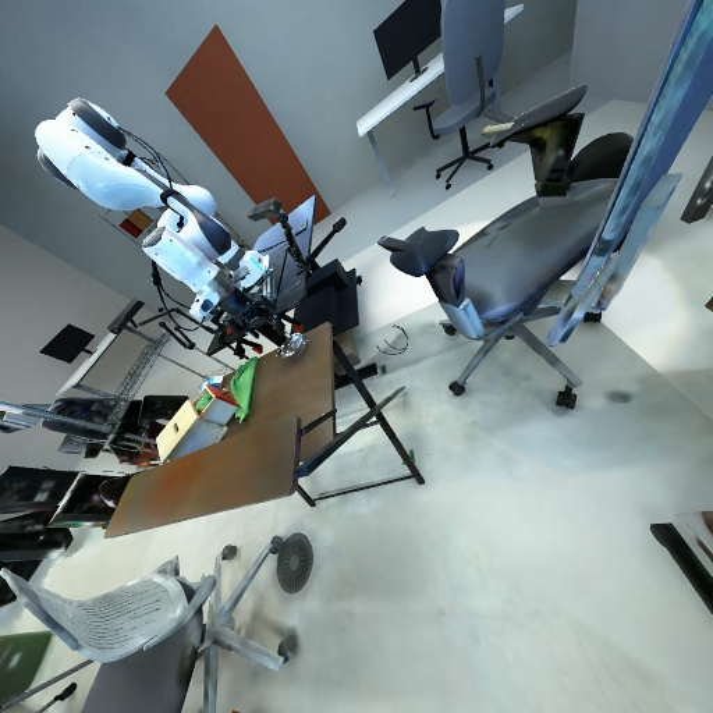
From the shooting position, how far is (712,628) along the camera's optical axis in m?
0.556

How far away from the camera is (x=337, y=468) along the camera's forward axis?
50.47 inches

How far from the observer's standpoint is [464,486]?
950 millimetres

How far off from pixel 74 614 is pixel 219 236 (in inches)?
43.70

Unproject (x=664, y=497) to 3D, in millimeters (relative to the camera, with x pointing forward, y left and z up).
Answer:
(690, -920, -422)

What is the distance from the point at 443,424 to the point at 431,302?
0.851 meters

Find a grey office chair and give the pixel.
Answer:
(577, 219)

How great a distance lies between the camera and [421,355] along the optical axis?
1.405 meters

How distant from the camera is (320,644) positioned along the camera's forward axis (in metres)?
0.911

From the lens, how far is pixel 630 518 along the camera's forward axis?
70.2cm

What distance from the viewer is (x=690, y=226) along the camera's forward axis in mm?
1046

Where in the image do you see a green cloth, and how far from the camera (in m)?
(247,390), 0.810 m

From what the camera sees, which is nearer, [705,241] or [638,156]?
[638,156]

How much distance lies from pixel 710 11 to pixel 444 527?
1.206m

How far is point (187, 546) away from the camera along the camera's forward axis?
60.16 inches

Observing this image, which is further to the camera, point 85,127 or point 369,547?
point 369,547

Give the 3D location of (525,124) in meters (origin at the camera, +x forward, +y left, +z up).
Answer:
(0.663, -0.485, 0.665)

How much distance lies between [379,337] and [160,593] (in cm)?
154.6

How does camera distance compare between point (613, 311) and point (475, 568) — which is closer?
point (475, 568)
